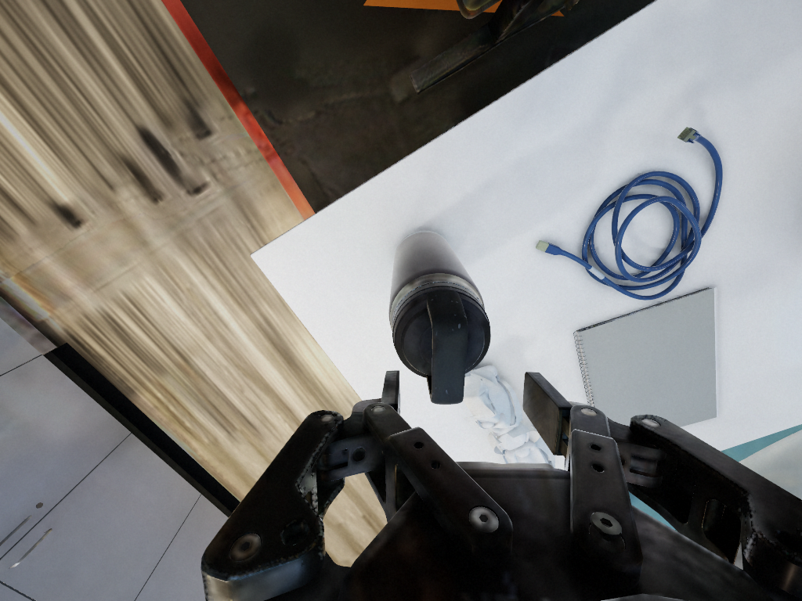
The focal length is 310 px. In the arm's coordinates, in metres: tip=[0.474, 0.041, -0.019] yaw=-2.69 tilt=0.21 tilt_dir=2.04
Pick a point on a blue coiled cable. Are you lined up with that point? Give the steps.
Blue coiled cable: at (696, 232)
Going straight down, the gripper lands at: (450, 353)
Gap right in the picture ≈ 0.352 m
Gap up in the picture ≈ 0.034 m
Picture right, in the arm's axes = (cos(yaw), sin(yaw)) = (cos(-2.69), sin(-2.69)) = (-0.900, -0.436)
Picture up, in the arm's axes = (-sin(yaw), cos(yaw)) = (0.436, -0.900)
Move = gap right × picture right + gap up × picture up = 0.352 × (-0.900, -0.436) + 0.034 × (0.436, -0.900) = (-0.302, -0.184) m
Goal = tip + move = (0.474, 0.041) + (-0.302, -0.184) = (0.172, -0.143) m
Distance to move = √((-0.302)² + (-0.184)²) = 0.354 m
Lined up (within 0.02 m)? 0.354 ≥ 0.02, so no
